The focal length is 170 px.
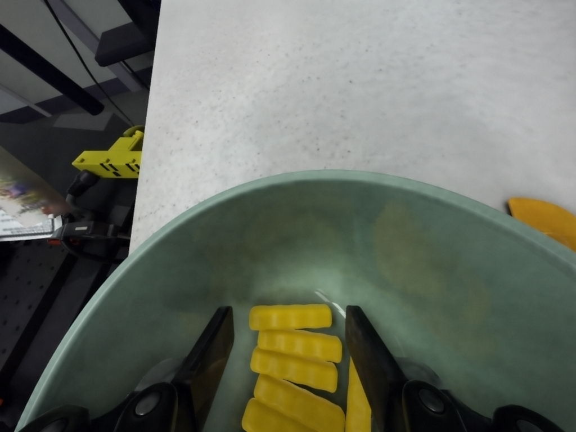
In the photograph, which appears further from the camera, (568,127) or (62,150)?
(62,150)

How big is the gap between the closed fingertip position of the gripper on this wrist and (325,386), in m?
0.04

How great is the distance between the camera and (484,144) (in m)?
0.14

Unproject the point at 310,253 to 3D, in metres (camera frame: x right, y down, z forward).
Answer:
(0.014, 0.023, 0.105)

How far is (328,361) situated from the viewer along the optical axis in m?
0.10

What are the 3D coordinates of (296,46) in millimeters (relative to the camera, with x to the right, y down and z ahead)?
(10, -217, 221)

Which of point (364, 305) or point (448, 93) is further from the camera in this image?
point (448, 93)

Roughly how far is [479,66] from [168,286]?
0.31 m

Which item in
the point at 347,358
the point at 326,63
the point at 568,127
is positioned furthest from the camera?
the point at 326,63

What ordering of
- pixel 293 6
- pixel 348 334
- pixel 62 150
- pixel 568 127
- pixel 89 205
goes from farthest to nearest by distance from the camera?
pixel 62 150 > pixel 89 205 > pixel 293 6 > pixel 568 127 > pixel 348 334

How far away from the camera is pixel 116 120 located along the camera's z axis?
1042mm

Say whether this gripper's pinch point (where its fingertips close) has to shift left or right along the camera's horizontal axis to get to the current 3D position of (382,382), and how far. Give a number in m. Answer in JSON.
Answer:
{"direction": "right", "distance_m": 0.030}

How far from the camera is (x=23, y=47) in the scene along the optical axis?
15.50 inches

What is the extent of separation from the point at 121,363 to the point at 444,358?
13.8 cm

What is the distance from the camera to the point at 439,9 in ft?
0.67

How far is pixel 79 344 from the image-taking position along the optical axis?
0.179ft

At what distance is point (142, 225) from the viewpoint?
6.65 inches

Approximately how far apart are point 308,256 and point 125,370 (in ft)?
0.30

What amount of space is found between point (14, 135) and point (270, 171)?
2.170 feet

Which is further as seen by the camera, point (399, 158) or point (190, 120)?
point (190, 120)

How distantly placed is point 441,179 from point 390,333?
123mm

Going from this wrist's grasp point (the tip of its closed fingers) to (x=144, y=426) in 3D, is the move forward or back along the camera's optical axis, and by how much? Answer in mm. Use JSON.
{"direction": "back", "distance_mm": 55}

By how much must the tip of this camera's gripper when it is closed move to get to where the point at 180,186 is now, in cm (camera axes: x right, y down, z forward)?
(-11.1, -8.4, 8.2)

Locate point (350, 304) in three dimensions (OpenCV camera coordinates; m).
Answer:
(0.041, 0.057, 0.111)

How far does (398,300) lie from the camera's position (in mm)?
94

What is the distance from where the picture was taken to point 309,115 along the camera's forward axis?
0.596 ft

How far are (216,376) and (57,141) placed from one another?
0.58 metres
